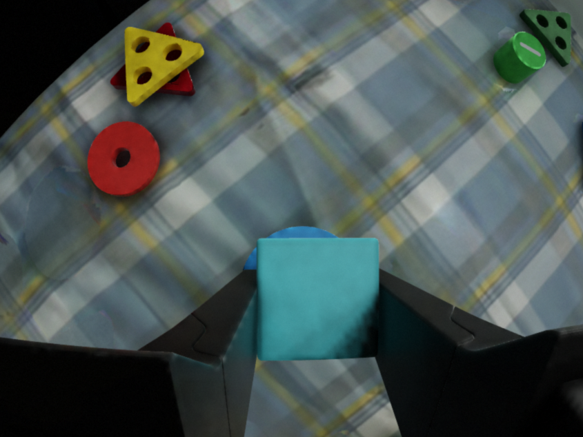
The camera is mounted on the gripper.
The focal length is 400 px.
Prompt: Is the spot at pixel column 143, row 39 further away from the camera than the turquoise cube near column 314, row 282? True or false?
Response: true

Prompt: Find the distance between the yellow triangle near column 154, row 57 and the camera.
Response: 21.2 cm

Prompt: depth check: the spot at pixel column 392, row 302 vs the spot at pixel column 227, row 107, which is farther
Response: the spot at pixel column 227, row 107

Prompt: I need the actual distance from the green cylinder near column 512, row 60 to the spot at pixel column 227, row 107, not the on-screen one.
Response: 18.7 cm

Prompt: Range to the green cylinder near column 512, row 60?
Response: 22.0 cm

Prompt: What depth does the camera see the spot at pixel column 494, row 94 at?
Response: 24.1 cm

